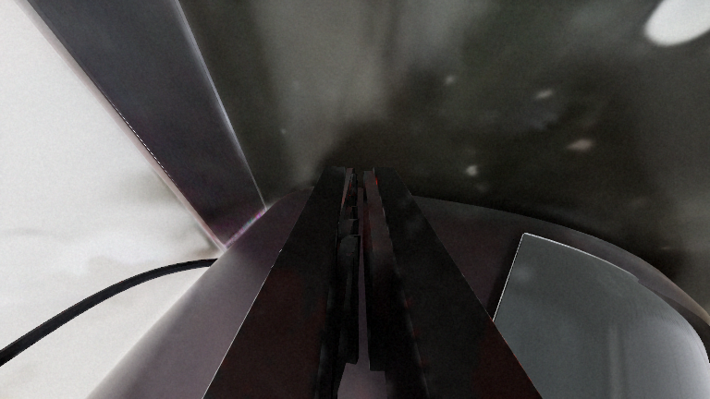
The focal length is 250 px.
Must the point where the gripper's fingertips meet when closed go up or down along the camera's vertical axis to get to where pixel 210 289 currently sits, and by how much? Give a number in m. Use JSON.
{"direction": "down", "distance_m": 0.047}

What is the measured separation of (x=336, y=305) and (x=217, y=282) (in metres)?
0.136

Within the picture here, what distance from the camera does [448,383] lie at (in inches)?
0.78

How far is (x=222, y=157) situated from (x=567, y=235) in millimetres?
258

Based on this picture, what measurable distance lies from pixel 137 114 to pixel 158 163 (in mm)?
39

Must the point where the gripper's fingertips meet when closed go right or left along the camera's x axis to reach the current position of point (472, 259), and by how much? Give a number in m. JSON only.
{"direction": "right", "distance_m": 0.049}

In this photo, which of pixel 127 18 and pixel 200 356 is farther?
pixel 127 18

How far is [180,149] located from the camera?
19.9cm

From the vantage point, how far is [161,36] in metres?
0.161

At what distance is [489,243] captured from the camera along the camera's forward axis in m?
0.113

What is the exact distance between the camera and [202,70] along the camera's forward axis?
0.629 ft

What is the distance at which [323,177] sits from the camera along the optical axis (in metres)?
0.069

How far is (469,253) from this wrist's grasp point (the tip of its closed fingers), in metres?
0.059

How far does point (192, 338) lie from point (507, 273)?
14.2 cm

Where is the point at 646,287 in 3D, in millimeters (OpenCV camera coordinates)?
(110, 33, 96)

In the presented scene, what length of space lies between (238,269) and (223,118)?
0.473 feet

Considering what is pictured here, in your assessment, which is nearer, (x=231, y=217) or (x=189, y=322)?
(x=189, y=322)

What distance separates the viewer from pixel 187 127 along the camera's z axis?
0.198 m

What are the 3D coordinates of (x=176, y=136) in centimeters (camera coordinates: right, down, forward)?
(-13.6, -4.8, 19.3)

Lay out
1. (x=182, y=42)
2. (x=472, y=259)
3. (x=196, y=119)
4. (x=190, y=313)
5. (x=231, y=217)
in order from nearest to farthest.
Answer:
(x=472, y=259) → (x=190, y=313) → (x=182, y=42) → (x=196, y=119) → (x=231, y=217)

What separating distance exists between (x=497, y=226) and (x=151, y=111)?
224 mm

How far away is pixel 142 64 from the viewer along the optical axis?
15.8 cm

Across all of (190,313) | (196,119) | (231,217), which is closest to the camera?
(190,313)

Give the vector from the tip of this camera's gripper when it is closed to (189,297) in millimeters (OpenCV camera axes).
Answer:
(-97, 54, 61)

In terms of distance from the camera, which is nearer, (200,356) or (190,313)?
(200,356)

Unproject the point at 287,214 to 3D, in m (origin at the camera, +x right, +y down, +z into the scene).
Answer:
(-0.046, 0.010, 0.172)

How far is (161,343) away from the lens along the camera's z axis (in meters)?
0.124
